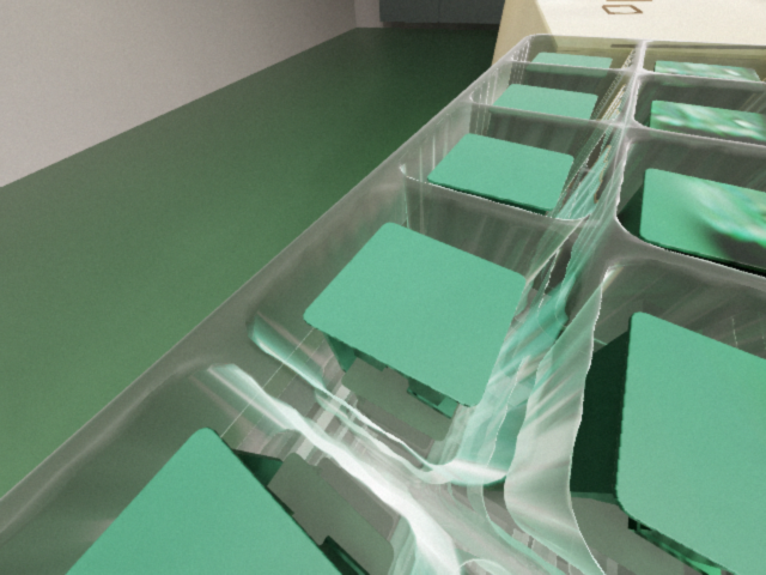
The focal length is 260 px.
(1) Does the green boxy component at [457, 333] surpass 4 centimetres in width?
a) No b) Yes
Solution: b) Yes
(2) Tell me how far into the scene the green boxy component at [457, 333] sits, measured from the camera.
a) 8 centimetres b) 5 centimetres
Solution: a) 8 centimetres
